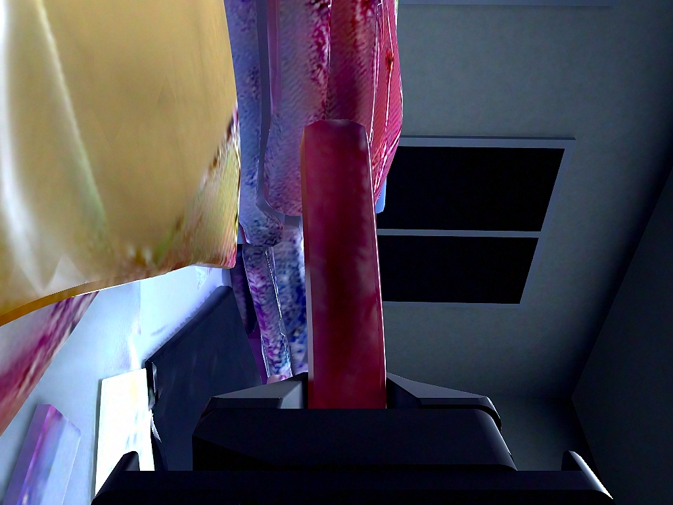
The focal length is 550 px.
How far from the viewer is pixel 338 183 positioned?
0.194 m

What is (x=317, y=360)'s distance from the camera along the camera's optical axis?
17.8cm

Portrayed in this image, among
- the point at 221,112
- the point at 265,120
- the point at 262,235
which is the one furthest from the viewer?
the point at 262,235

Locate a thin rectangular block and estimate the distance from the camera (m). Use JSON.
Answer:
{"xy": [44, 457], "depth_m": 0.270}

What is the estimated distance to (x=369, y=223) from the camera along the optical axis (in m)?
0.194

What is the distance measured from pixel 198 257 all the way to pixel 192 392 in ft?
0.879

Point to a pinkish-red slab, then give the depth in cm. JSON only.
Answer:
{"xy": [332, 249], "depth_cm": 18.8}

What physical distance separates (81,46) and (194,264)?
0.452 feet

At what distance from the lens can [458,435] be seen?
121 millimetres

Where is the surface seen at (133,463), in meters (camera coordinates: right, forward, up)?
(-0.042, 0.114, -0.044)

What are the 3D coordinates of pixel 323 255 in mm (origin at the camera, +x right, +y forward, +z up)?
(-4, 187, -1)

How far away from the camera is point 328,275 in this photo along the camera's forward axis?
185 millimetres

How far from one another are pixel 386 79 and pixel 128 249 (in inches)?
17.23

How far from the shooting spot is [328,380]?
0.572 ft

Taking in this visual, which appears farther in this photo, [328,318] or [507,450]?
[328,318]

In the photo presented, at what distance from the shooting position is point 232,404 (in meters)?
0.132

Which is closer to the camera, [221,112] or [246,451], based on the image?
[246,451]

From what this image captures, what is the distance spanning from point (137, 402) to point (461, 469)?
0.346m

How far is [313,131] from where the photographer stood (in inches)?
7.84
